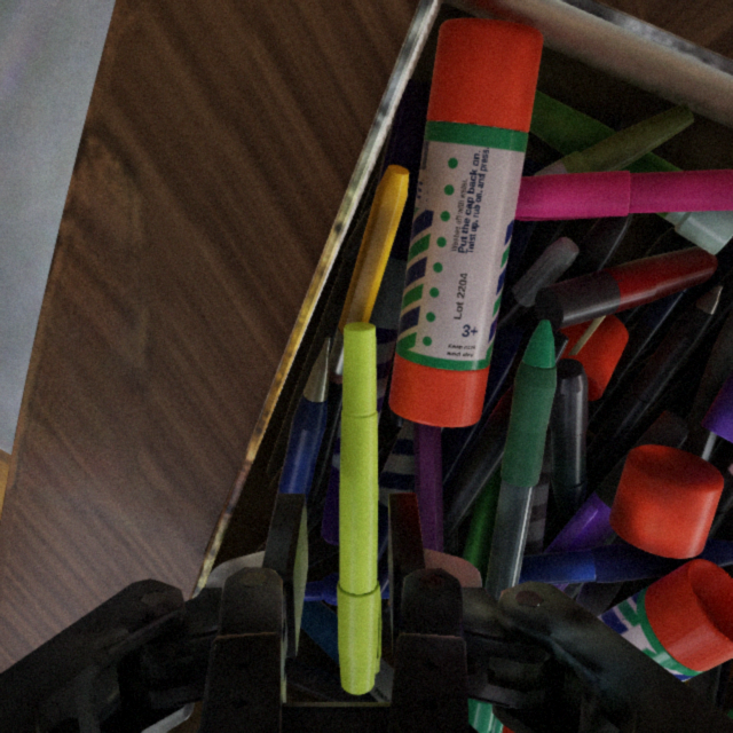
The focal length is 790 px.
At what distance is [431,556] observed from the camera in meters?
0.177

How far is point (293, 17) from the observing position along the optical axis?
9.67 inches

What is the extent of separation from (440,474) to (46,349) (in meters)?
0.160

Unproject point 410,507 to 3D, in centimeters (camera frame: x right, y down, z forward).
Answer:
(1.1, 3.4, 19.2)

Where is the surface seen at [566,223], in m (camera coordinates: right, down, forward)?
(0.066, -0.047, 0.259)

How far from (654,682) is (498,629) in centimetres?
3.2

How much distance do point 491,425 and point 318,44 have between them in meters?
0.131

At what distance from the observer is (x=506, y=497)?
0.218m

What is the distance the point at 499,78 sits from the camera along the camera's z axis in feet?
0.616

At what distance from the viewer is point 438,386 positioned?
0.208 meters

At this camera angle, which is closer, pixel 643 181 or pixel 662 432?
pixel 643 181

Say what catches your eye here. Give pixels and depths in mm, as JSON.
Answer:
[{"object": "lime highlighter", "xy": [356, 387], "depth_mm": 206}, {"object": "orange cap", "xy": [676, 506], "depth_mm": 208}, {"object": "ballpoint pen", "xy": [518, 443], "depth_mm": 213}, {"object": "glue stick", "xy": [490, 126], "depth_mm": 192}, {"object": "pink highlighter", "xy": [706, 194], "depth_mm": 204}, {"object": "dark red marker", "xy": [589, 294], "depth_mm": 213}]

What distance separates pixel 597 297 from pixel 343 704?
5.17 inches

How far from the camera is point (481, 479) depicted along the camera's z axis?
9.10 inches

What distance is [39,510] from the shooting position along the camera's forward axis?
0.323 meters

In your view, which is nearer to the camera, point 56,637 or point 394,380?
point 56,637

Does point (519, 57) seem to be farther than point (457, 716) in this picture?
Yes

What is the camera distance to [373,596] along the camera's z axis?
22.6cm
